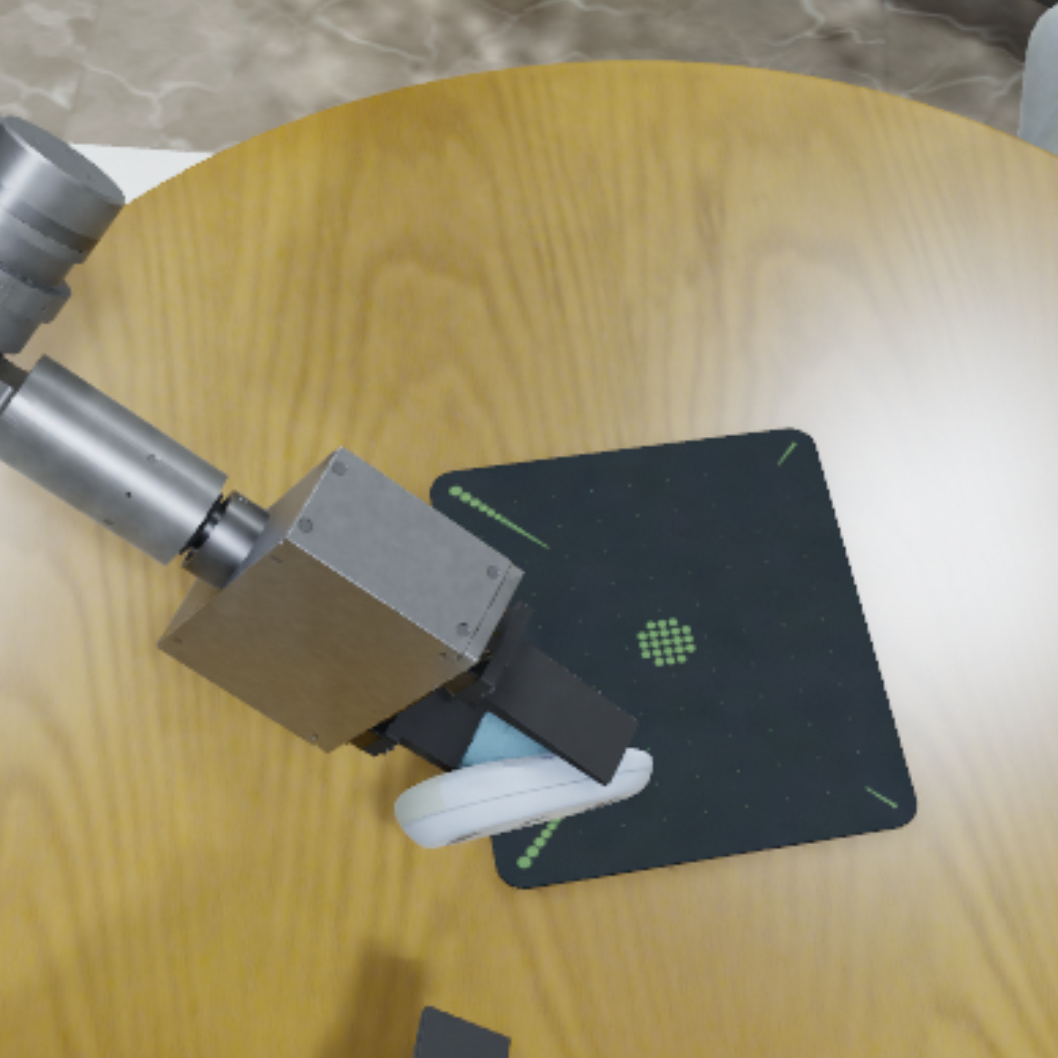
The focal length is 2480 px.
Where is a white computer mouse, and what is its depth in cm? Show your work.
Pixel: (488, 784)
Edges: (398, 821), (649, 758)
Apparent size = √((649 - 398)² + (821 - 758)²) = 259 px
Physical size ≈ 10.3 cm
Depth = focal length × physical size / apparent size = 2480 × 10.3 / 259 = 98.6 cm
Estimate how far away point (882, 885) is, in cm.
117.9
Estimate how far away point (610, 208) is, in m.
1.403
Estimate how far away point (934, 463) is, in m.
1.323
